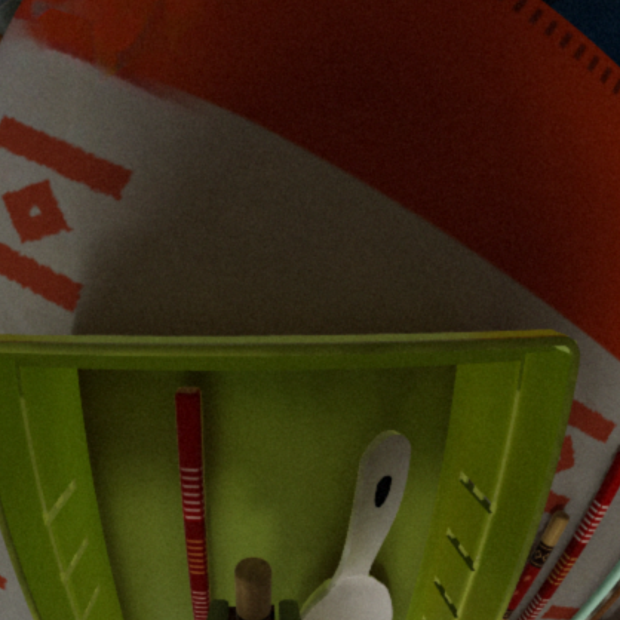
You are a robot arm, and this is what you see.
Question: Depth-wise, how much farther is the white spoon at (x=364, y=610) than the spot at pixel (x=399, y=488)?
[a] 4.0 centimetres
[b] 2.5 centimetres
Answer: [a]

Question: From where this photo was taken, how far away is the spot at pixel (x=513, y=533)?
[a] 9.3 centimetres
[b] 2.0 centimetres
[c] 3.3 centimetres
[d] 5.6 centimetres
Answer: [a]

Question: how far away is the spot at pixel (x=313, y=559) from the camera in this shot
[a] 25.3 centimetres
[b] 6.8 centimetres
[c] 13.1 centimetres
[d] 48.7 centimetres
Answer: [c]

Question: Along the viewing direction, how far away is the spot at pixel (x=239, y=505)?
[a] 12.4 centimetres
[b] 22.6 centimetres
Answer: [a]

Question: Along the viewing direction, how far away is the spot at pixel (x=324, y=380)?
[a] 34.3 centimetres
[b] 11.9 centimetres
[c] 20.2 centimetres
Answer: [b]

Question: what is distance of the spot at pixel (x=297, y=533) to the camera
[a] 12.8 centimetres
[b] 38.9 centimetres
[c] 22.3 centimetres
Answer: [a]

